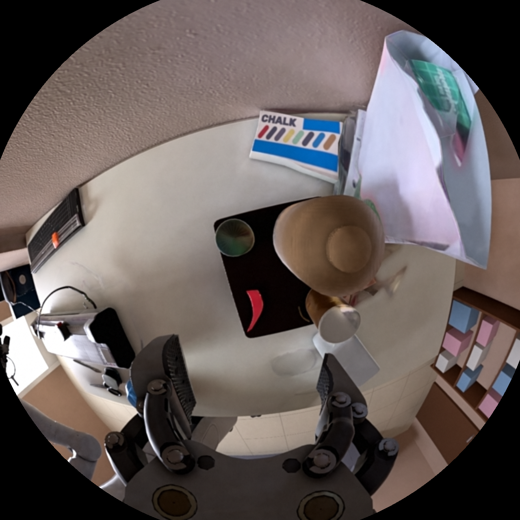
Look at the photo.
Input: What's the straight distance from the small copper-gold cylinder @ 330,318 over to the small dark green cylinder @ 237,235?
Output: 11.5 cm
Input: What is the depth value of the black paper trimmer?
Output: 26.8 cm
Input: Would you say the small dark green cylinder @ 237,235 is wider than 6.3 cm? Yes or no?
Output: No
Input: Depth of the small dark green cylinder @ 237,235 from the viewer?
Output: 17.1 cm
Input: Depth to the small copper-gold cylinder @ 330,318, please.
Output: 16.3 cm
